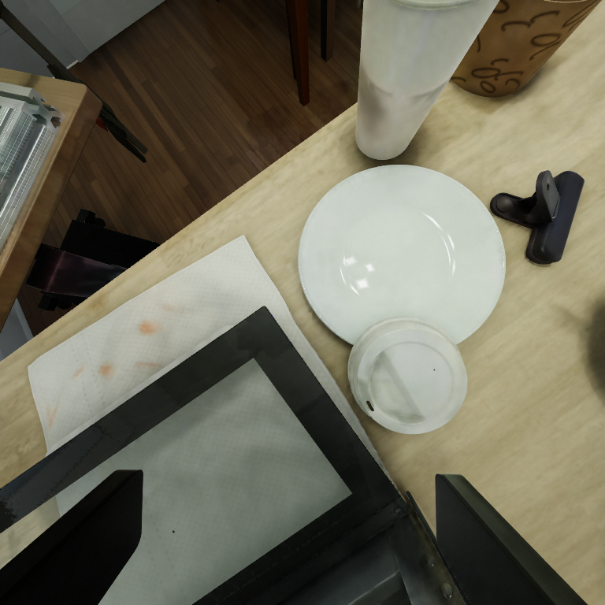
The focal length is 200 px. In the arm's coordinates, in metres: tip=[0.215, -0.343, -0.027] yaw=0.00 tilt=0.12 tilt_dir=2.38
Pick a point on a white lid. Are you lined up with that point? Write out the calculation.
White lid: at (404, 390)
Going straight down, the gripper lands at: (305, 401)
Offset right in the picture: about 0.074 m
Offset up in the picture: about 0.004 m
Picture right, in the arm's axes = (cos(yaw), sin(yaw)) = (cos(0.00), sin(0.00)) = (1.000, 0.000)
Picture up, in the arm's axes = (-sin(yaw), cos(yaw)) = (0.000, 1.000)
Move = offset right * picture right + offset up * picture up = 0.074 * (1.000, 0.000) + 0.004 * (0.000, 1.000) = (0.074, 0.004) m
Goal = tip + move = (0.215, -0.343) + (0.074, 0.004) = (0.289, -0.339) m
Length of the move = sqrt(0.074^2 + 0.004^2) = 0.074 m
Lined up (within 0.02 m)? 0.074 >= 0.02, so no
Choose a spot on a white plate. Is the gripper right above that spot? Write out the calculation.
White plate: at (434, 234)
Going straight down, the gripper lands at: (305, 401)
Offset right in the picture: about 0.120 m
Offset up in the picture: about 0.139 m
Picture right, in the arm's axes = (cos(yaw), sin(yaw)) = (cos(0.00), sin(0.00)) = (1.000, 0.000)
Picture up, in the arm's axes = (-sin(yaw), cos(yaw)) = (0.000, 1.000)
Move = offset right * picture right + offset up * picture up = 0.120 * (1.000, 0.000) + 0.139 * (0.000, 1.000) = (0.120, 0.139) m
Goal = tip + move = (0.215, -0.343) + (0.120, 0.139) = (0.335, -0.204) m
Length of the move = sqrt(0.120^2 + 0.139^2) = 0.184 m
Lined up (within 0.02 m)? 0.184 >= 0.02, so no
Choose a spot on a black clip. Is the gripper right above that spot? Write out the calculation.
Black clip: at (552, 219)
Going straight down, the gripper lands at: (305, 401)
Offset right in the picture: about 0.210 m
Offset up in the picture: about 0.143 m
Picture right, in the arm's axes = (cos(yaw), sin(yaw)) = (cos(0.00), sin(0.00)) = (1.000, 0.000)
Picture up, in the arm's axes = (-sin(yaw), cos(yaw)) = (0.000, 1.000)
Move = offset right * picture right + offset up * picture up = 0.210 * (1.000, 0.000) + 0.143 * (0.000, 1.000) = (0.210, 0.143) m
Goal = tip + move = (0.215, -0.343) + (0.210, 0.143) = (0.425, -0.200) m
Length of the move = sqrt(0.210^2 + 0.143^2) = 0.254 m
Lined up (within 0.02 m)? 0.254 >= 0.02, so no
